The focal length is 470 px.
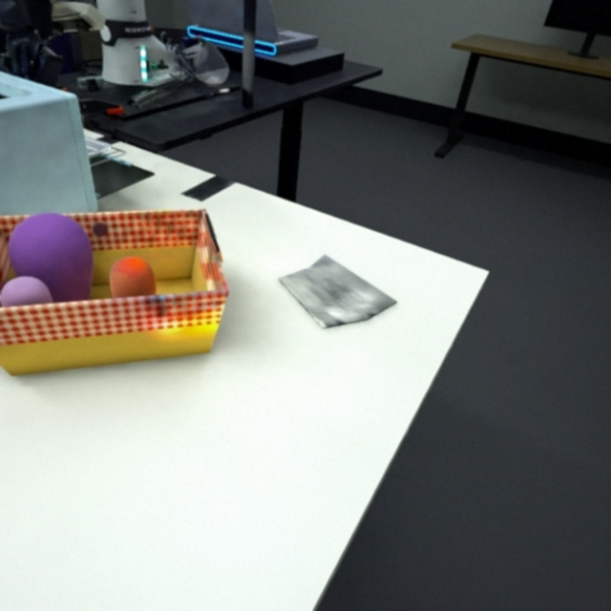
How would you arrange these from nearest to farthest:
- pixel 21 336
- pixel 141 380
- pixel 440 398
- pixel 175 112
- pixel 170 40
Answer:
pixel 21 336 < pixel 141 380 < pixel 175 112 < pixel 440 398 < pixel 170 40

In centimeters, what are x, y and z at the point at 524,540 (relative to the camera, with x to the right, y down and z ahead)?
(55.3, 59.4, 117.9)

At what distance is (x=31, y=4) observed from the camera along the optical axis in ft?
2.270

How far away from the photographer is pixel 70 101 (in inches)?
24.64

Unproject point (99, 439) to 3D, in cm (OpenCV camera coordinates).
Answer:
(-19.7, 12.8, 44.7)

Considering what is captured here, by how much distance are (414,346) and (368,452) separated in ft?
0.593

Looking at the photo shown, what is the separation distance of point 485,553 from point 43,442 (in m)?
1.096

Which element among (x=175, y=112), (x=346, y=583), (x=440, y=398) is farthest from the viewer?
(x=440, y=398)

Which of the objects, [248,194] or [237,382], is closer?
[237,382]

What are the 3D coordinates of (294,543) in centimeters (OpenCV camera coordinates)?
(-0.9, 19.8, 38.7)

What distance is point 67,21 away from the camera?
775mm

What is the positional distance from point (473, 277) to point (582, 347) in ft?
4.470

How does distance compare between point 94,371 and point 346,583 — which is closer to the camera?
point 94,371

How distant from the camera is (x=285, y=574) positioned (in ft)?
1.207

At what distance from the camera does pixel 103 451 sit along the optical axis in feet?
1.436

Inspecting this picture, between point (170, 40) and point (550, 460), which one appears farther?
point (170, 40)

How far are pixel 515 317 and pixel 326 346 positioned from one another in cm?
159.3

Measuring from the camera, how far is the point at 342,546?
38.9 centimetres

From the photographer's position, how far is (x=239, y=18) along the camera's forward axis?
1.565 m

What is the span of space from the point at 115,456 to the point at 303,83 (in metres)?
1.448

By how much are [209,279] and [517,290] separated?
1879 mm

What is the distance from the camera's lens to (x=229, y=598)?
0.351 metres

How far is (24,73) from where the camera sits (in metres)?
0.720
